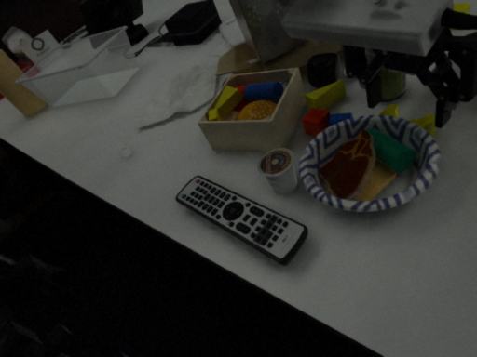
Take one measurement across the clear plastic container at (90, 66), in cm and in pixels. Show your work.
True size ≈ 33.7 cm
Edge pixels: (28, 88), (134, 56)
Size in pixels = √((134 - 28)² + (88 - 56)²) = 111 px
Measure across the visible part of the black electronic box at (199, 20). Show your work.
True size ≈ 15.7 cm
Edge pixels: (169, 35), (217, 12)
Size in pixels = √((217 - 169)² + (35 - 12)²) = 53 px
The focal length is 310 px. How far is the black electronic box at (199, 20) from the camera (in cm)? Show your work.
Distance = focal length · true size / size in pixels = 310 · 15.7 / 53 = 91.8 cm
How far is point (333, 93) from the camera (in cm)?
49.5
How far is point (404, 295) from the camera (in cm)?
28.9
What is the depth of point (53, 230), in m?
1.630
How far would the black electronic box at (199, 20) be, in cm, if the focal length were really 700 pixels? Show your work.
Distance = focal length · true size / size in pixels = 700 · 15.7 / 53 = 207.4 cm
